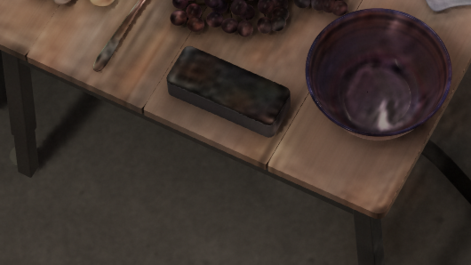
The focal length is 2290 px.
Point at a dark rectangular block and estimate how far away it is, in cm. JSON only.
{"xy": [243, 96], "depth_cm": 249.6}
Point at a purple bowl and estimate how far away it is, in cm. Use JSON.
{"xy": [402, 60], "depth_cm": 254.2}
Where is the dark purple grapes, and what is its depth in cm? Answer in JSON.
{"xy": [267, 5], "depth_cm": 255.7}
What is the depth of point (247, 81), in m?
2.50
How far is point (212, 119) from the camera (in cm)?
251.9
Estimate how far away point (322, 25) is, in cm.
257.9
